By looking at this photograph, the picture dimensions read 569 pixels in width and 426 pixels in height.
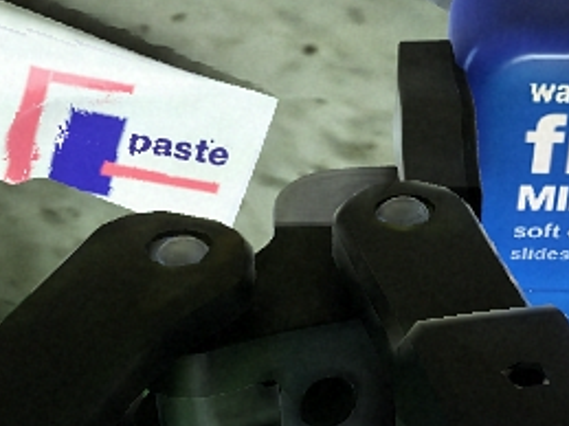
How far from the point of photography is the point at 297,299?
0.126 m

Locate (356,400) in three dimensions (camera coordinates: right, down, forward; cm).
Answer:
(0.6, 1.6, 12.8)

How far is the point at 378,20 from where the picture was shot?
24.3 centimetres

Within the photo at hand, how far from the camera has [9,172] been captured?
260 mm

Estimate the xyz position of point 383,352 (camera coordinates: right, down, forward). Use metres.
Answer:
(0.007, 0.010, 0.114)

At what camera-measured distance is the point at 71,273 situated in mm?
120

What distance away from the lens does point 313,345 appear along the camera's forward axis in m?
0.124

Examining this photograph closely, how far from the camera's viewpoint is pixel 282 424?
126mm

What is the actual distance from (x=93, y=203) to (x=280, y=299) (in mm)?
157

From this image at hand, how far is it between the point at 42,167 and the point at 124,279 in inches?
5.93

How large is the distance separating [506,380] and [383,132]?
0.163 metres

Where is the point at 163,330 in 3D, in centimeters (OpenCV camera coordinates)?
(-0.9, 0.9, 11.4)

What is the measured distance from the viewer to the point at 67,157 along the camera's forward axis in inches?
10.40

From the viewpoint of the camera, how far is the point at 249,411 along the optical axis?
127 millimetres

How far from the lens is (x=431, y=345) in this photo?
0.103 meters
